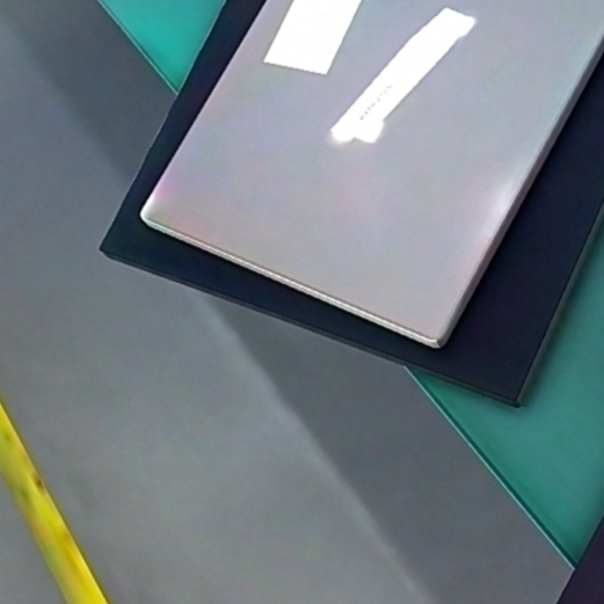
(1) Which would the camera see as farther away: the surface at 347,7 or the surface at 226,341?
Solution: the surface at 226,341
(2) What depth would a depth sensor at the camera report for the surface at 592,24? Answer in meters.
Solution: approximately 0.75 metres
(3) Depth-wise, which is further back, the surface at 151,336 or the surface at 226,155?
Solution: the surface at 151,336
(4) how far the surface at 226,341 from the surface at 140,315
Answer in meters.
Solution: approximately 0.15 metres
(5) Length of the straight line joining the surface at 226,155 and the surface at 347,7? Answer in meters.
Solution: approximately 0.13 metres
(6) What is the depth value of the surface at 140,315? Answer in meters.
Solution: approximately 1.69 metres
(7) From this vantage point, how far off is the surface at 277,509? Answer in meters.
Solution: approximately 1.52 metres
